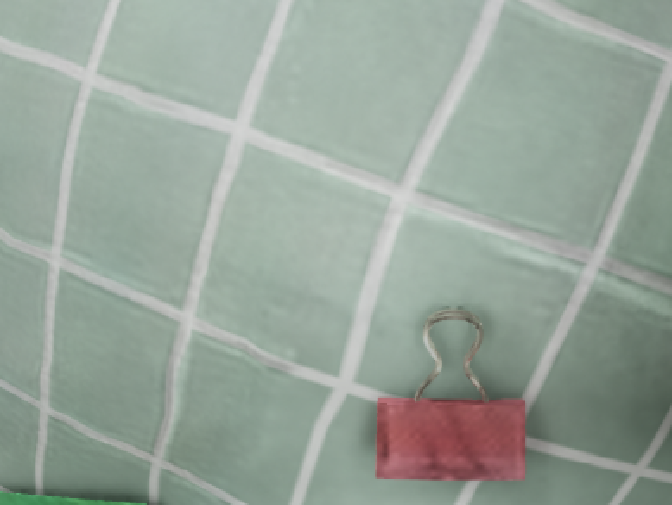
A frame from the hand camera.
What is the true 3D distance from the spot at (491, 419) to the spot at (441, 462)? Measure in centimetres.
roughly 1.5 cm

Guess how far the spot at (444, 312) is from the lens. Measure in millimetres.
roughly 127 mm

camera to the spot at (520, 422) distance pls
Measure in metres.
roughly 0.128 m

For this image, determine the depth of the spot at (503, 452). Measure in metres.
roughly 0.127 m

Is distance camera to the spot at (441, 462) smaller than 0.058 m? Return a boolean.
false

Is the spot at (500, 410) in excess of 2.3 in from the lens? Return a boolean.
true

